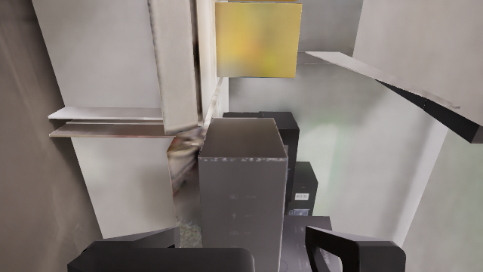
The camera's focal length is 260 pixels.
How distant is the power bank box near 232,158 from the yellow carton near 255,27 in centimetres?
20.2
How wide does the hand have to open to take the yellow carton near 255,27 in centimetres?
10.7
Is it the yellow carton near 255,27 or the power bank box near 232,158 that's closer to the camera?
power bank box
